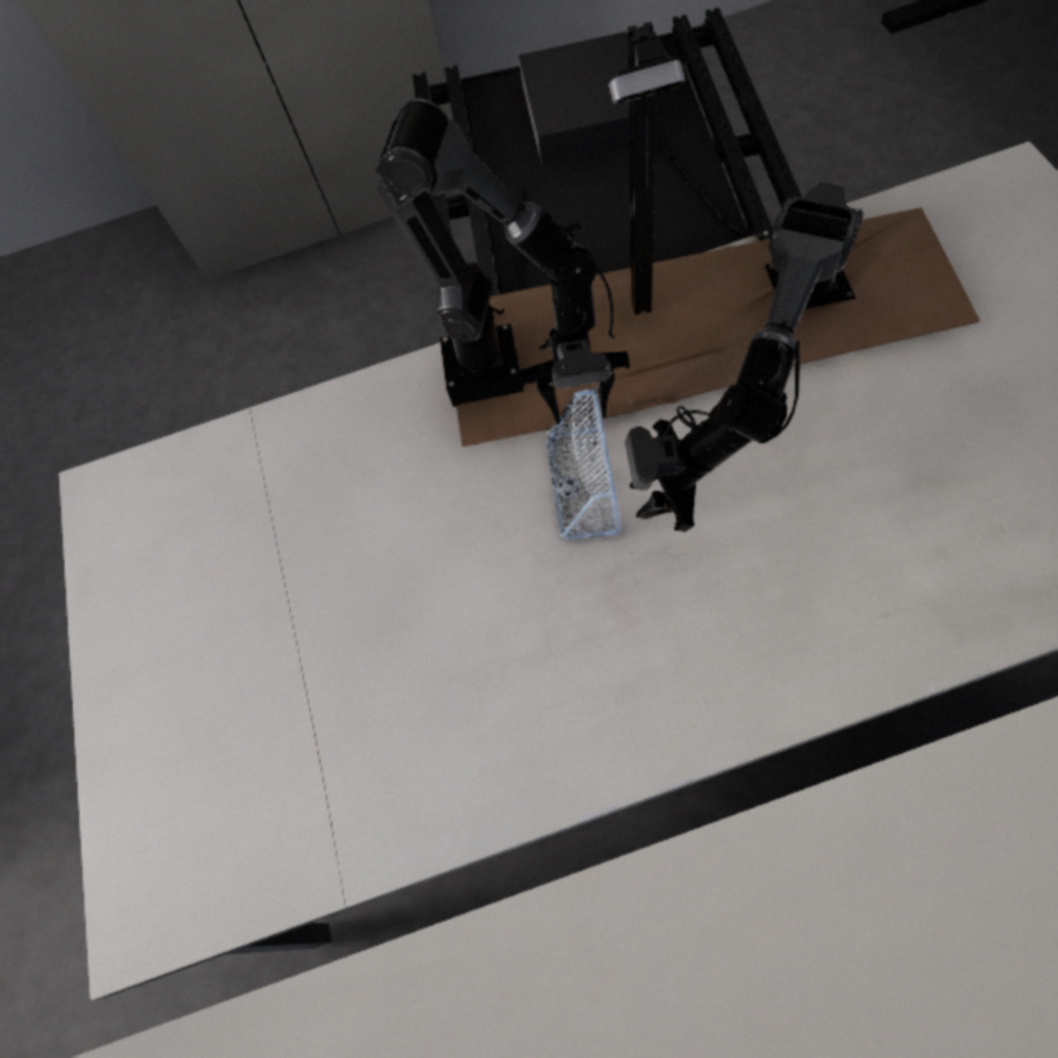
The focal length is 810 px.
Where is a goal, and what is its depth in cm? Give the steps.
Pixel: (552, 471)
Edges: (571, 400), (591, 537)
Size in the image = sqrt((591 - 571)^2 + (537 - 400)^2) = 138 px
Actual size ≈ 21.0 cm
Depth = focal length * actual size / size in the image = 810 * 21.0 / 138 = 123.3 cm
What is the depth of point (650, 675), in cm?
114.3
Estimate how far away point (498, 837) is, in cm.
107.4
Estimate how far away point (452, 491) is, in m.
1.314
